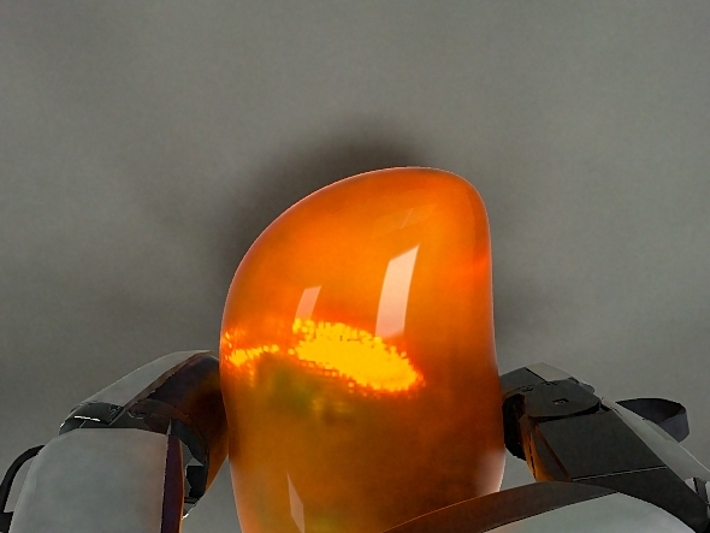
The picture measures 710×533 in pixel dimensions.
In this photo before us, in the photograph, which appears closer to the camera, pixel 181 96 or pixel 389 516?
pixel 389 516

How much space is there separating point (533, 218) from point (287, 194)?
0.07 m

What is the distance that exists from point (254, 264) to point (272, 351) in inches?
0.74

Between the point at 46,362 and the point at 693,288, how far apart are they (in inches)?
7.52

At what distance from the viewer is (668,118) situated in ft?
0.70

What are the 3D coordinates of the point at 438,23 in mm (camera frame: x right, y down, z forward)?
(19, -56, 200)

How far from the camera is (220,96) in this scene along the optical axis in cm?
21.2

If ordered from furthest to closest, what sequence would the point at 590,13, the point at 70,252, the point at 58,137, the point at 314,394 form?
the point at 70,252 → the point at 58,137 → the point at 590,13 → the point at 314,394

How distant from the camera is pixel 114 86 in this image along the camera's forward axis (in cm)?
21.1

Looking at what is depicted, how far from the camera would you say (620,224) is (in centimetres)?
23.1

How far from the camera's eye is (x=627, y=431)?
161 millimetres

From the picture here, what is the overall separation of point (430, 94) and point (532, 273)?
0.201 feet

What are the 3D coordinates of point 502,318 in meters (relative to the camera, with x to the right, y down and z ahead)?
(0.042, 0.015, 0.250)

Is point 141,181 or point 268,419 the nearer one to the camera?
point 268,419

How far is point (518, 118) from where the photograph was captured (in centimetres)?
21.4

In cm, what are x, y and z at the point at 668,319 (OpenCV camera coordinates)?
(9.0, 1.5, 24.8)

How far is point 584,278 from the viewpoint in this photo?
24.1 cm

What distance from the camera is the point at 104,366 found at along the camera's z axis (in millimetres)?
264

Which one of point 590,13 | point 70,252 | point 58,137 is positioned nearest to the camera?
point 590,13

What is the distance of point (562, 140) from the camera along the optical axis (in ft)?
0.71

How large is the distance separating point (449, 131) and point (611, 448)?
0.09m

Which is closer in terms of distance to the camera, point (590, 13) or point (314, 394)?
point (314, 394)

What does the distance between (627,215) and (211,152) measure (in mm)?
110
